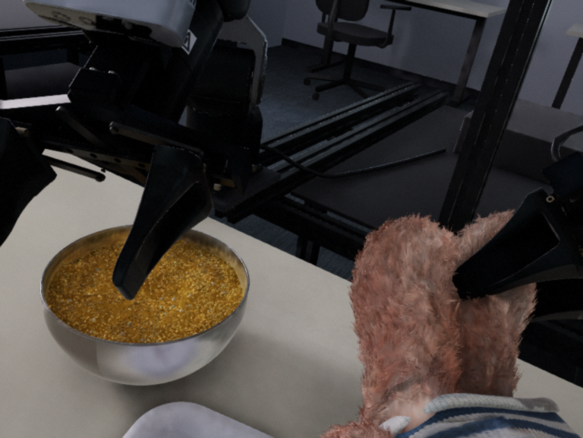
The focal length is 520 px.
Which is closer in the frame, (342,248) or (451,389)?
(451,389)

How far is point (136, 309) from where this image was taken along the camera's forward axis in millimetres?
372

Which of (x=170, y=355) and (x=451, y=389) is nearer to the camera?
(x=451, y=389)

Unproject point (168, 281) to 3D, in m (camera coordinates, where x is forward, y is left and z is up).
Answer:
(0.407, 0.097, -0.049)

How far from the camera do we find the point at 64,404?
0.363 m

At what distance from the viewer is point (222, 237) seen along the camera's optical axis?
1.895ft

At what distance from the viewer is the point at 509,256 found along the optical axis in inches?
12.13

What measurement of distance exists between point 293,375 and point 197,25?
27.1 centimetres

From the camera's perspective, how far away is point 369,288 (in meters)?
0.300

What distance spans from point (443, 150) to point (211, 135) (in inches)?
19.91

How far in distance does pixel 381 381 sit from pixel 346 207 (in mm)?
431

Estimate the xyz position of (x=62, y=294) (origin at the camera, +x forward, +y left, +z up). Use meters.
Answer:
(0.372, 0.165, -0.055)

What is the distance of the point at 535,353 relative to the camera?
2.691 feet

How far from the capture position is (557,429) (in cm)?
26.4

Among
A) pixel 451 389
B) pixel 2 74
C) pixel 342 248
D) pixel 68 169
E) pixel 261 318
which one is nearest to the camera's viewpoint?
pixel 451 389

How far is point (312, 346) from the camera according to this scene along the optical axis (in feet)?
1.471

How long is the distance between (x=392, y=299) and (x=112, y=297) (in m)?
0.209
